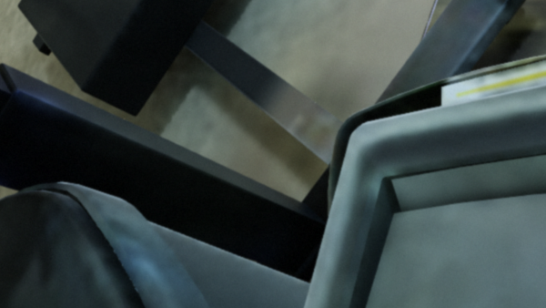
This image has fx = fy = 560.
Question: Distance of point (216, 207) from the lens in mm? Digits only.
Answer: 601

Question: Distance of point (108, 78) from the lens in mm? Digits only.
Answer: 1025

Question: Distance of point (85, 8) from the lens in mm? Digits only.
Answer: 1104

